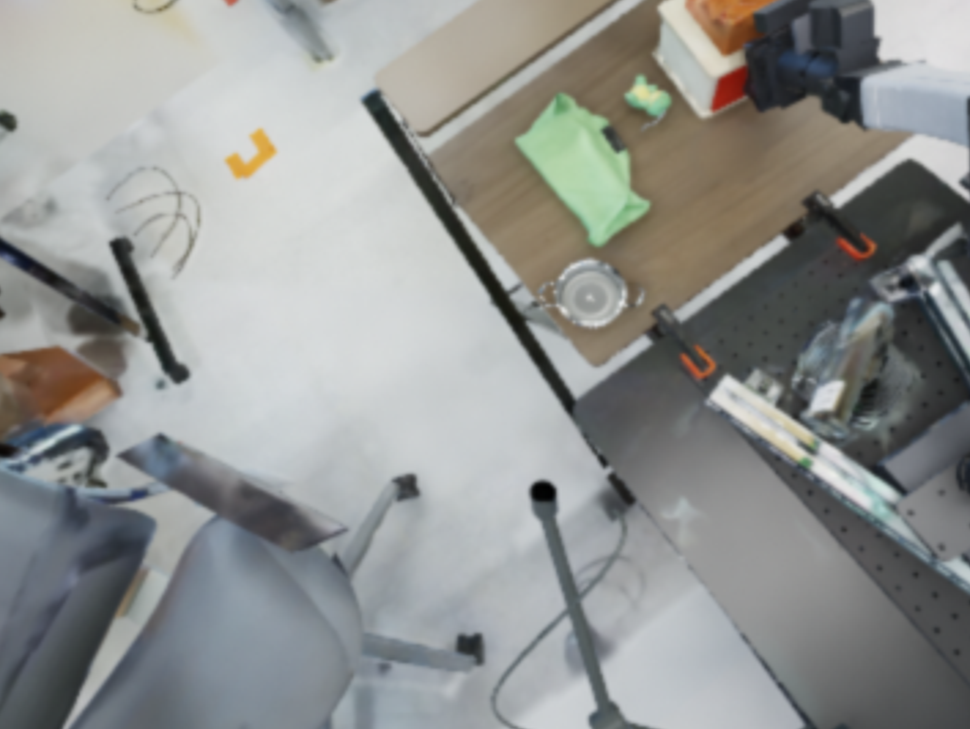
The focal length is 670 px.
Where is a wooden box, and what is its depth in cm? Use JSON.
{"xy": [708, 89], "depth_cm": 97.7}
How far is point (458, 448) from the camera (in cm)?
164.2
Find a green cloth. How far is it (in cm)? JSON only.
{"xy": [554, 143], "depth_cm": 106.0}
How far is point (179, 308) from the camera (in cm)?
195.9
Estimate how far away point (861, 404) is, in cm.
82.3
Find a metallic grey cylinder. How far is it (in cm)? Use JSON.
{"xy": [853, 365], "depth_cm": 80.6}
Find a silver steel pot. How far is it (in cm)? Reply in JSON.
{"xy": [604, 291], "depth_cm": 97.4}
